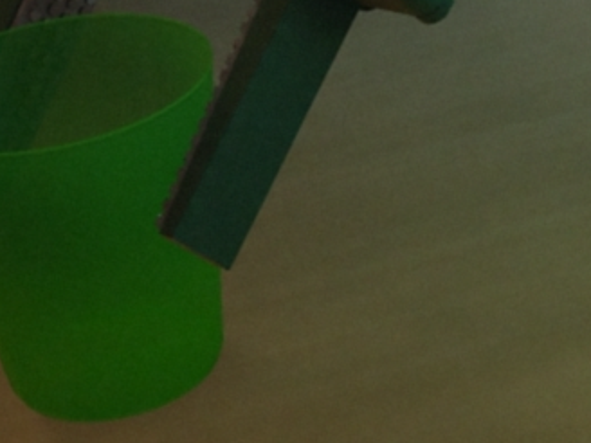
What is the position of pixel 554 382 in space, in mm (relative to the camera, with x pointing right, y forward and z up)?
(64, 502, -40)

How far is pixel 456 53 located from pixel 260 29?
217 mm

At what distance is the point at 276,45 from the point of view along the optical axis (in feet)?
1.559

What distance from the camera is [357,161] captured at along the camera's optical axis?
24.58 inches

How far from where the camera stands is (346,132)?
2.110 feet

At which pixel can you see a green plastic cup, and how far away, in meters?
(98, 98), 0.531 meters

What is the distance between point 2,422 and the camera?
525 mm

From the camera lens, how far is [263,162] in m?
0.484

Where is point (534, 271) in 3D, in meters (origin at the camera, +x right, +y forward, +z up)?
(0.065, 0.551, -0.014)

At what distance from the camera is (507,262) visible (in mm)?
557

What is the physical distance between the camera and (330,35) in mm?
488

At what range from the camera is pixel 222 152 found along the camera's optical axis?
1.550 ft
